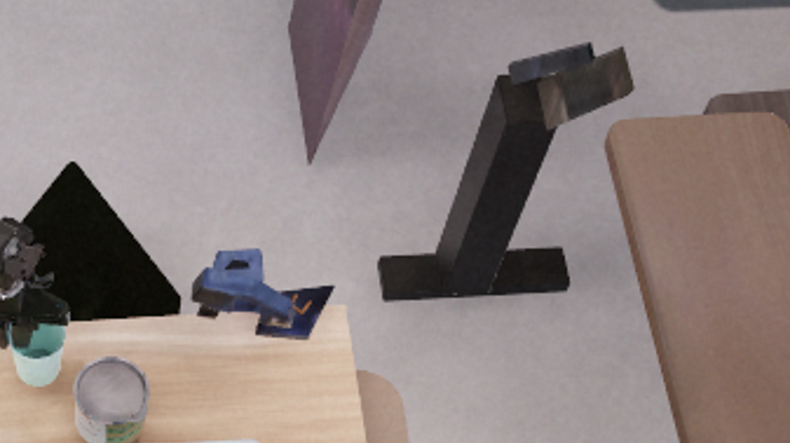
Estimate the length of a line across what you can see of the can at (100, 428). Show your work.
Physical size ≈ 5.7 cm
Edge pixels: (75, 422), (138, 437)
Size in pixels = √((138 - 75)² + (437 - 422)²) = 65 px
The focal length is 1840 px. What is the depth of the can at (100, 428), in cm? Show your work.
Depth = focal length × physical size / size in pixels = 1840 × 5.7 / 65 = 161.4 cm
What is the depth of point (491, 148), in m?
2.228
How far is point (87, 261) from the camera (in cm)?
229.3
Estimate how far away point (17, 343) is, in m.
1.581
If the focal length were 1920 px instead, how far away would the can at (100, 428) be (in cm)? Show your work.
Depth = focal length × physical size / size in pixels = 1920 × 5.7 / 65 = 168.4 cm
